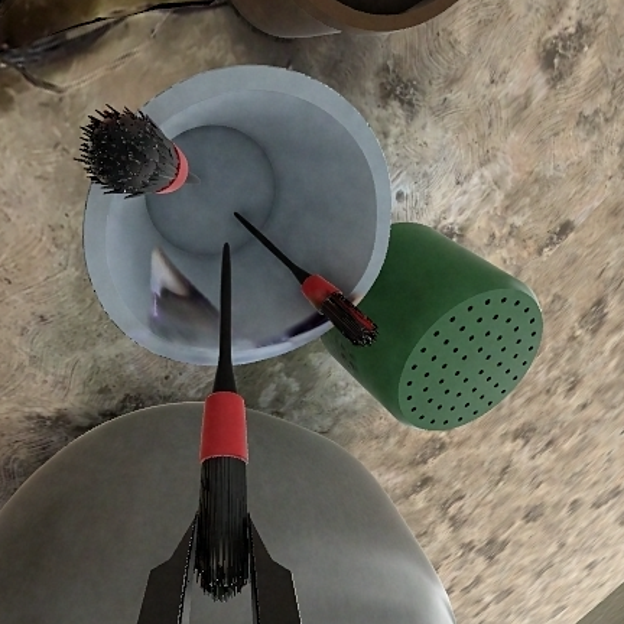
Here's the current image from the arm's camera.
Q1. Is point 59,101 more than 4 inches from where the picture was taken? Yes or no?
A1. Yes.

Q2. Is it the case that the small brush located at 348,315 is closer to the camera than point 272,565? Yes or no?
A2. No.

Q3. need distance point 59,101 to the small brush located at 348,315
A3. 12.2 inches.

